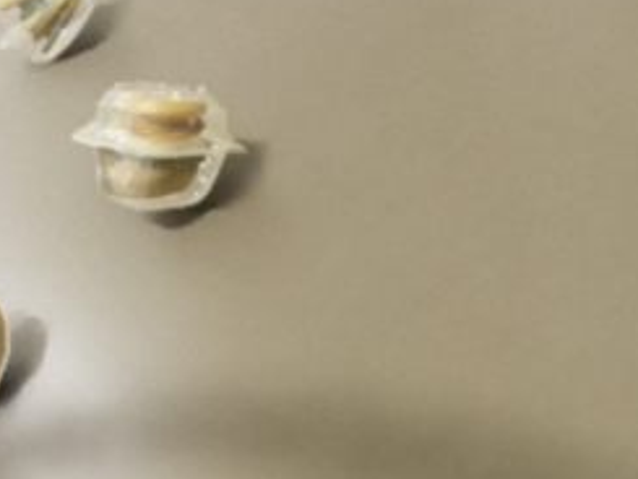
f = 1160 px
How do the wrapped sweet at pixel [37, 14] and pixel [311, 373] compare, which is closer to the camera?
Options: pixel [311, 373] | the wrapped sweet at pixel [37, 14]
pixel [311, 373]
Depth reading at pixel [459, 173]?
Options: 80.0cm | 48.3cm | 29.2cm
29.2cm
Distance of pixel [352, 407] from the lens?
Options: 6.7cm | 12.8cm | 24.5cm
24.5cm
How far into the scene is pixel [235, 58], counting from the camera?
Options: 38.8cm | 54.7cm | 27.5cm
38.8cm
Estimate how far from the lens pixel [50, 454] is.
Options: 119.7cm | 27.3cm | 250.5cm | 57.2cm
27.3cm
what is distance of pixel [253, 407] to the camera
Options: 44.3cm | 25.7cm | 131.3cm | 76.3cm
25.7cm
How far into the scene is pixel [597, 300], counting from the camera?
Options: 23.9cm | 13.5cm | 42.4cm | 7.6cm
23.9cm
